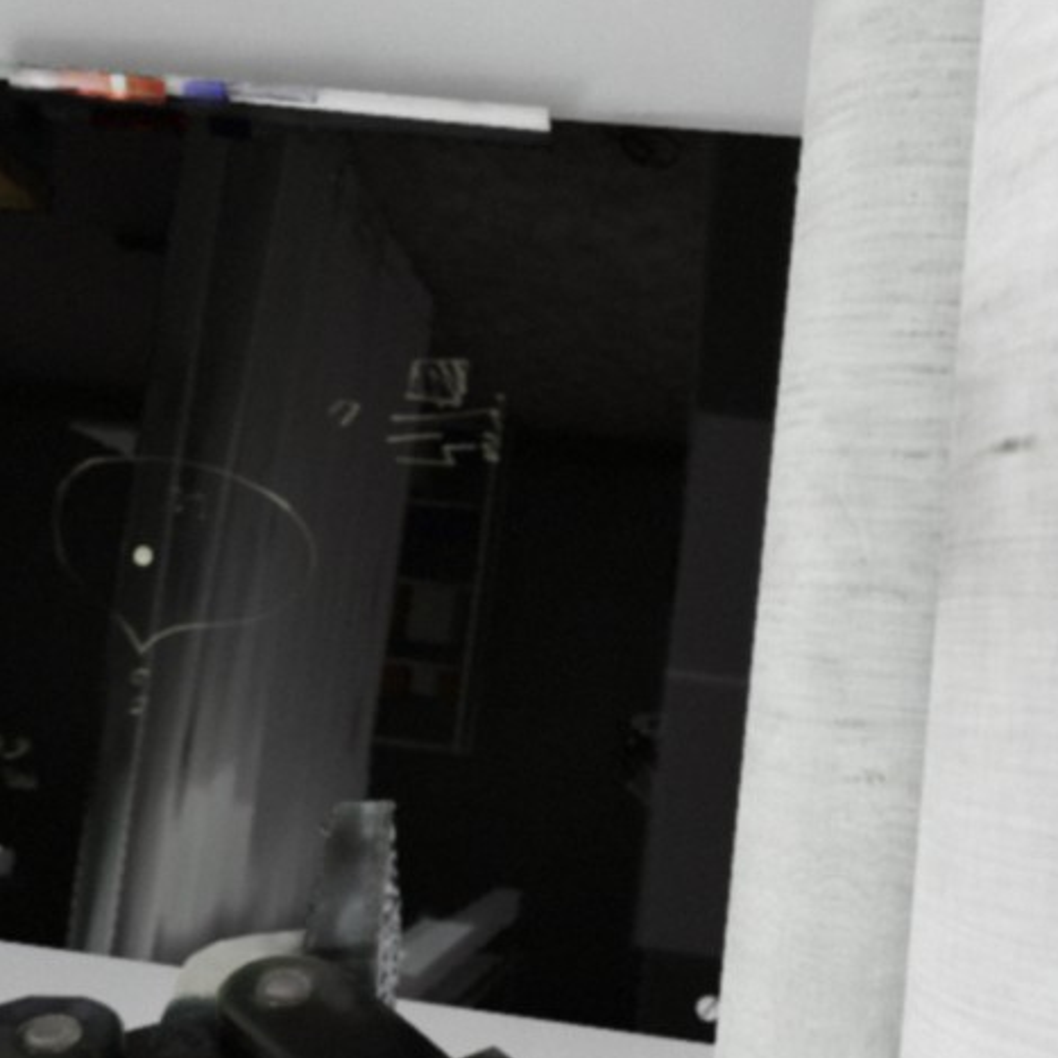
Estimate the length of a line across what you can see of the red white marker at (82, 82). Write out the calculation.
Physical span ≈ 16.5 cm
Edges: (9, 74), (165, 92)
Span in the image = √((165 − 9)² + (92 − 74)²) = 157 px
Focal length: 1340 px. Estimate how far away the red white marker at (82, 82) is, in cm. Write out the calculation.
Distance from the camera = focal length × physical span ÷ span in the image = 1340 × 16.5 ÷ 157 = 140.8 cm
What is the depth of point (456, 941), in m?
1.329
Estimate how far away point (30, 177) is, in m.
1.397
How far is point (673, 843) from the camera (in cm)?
130.1
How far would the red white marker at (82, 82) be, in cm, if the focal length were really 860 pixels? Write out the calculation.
Distance from the camera = focal length × physical span ÷ span in the image = 860 × 16.5 ÷ 157 = 90.4 cm
